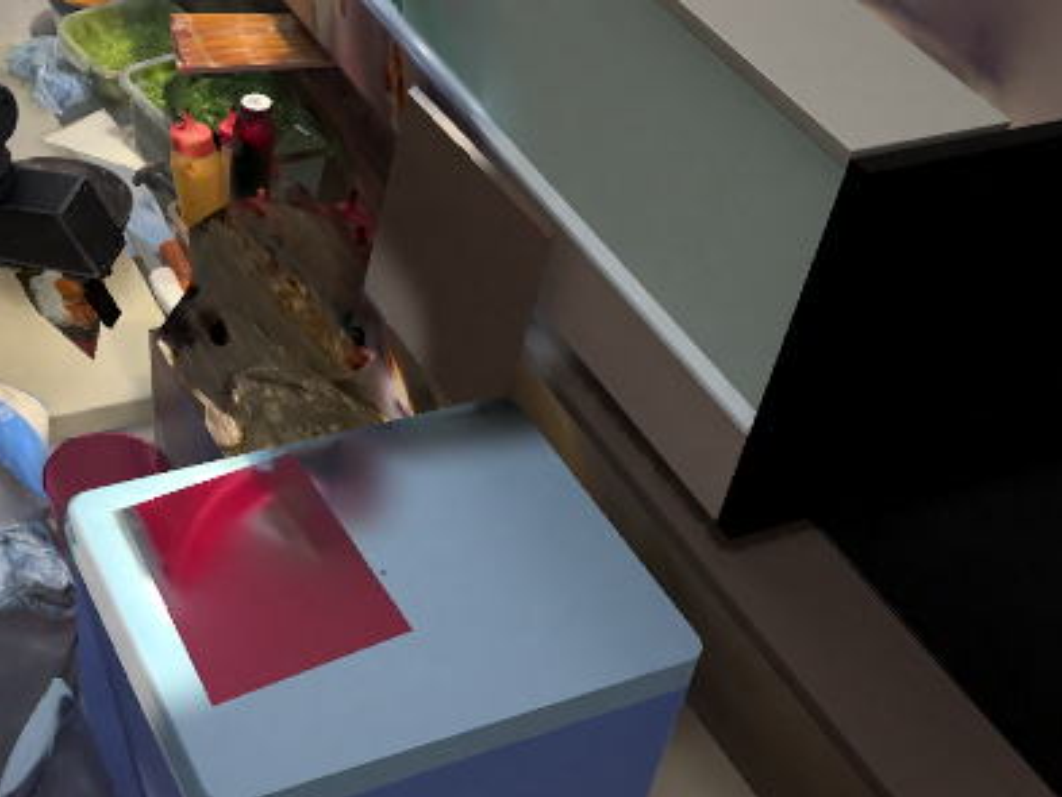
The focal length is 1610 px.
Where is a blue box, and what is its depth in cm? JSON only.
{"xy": [252, 638], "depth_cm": 120.7}
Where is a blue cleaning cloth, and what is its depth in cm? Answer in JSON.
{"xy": [52, 79], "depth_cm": 204.2}
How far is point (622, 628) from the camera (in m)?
1.25
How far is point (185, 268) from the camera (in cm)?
182.6
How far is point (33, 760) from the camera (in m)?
1.33
